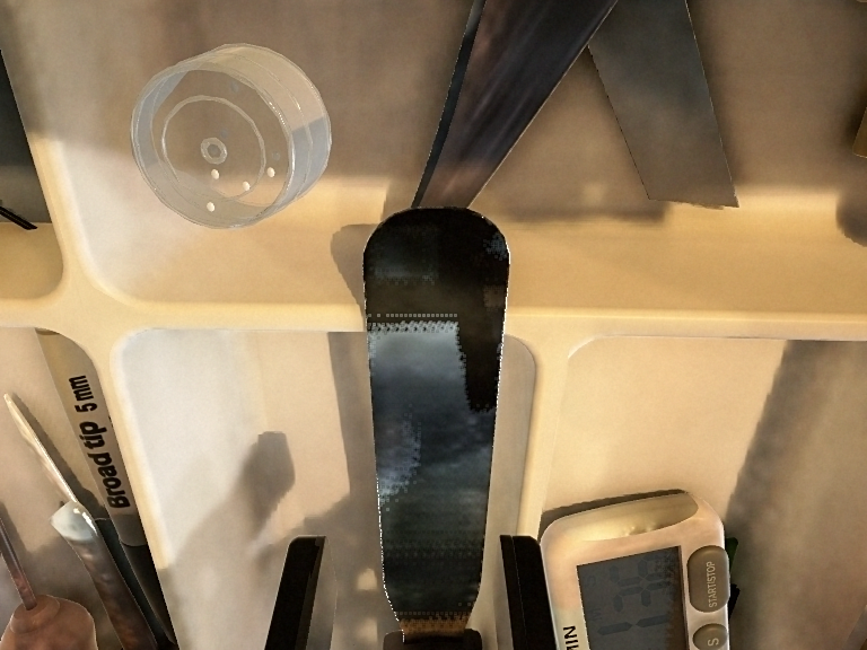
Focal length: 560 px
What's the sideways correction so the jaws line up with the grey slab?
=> 5.8 cm right, more or less.
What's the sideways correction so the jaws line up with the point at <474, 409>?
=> 1.2 cm right, more or less.
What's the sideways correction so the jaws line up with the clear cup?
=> 3.1 cm left, more or less.
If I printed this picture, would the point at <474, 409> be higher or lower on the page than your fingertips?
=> In the picture, the point at <474, 409> appears higher than the fingertips.
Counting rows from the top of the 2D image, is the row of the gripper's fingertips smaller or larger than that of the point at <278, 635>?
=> The row number is smaller for the gripper's fingertips.
